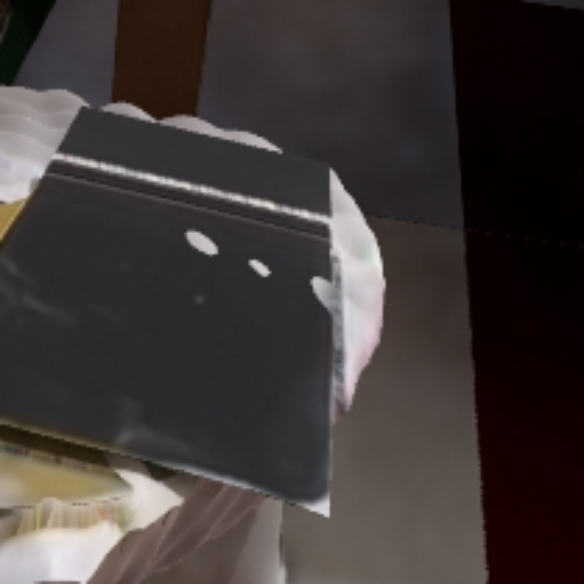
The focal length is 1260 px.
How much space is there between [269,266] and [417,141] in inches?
21.59

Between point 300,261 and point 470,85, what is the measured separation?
2.070 ft

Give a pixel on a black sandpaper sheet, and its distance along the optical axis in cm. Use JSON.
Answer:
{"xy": [199, 375], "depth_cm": 39.0}

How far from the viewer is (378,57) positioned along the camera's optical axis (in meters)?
1.06

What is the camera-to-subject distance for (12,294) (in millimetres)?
398

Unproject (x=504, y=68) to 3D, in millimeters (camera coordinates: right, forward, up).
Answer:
(169, 1075, 179)

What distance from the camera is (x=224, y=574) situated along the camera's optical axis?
0.52m

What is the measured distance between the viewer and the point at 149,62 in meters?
0.65

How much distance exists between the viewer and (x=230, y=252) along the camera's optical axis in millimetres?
442

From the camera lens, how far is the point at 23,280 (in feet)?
1.33

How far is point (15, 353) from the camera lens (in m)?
0.38

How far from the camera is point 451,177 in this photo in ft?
3.08

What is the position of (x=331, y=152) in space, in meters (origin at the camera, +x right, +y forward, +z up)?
(0.027, 0.942, 0.100)
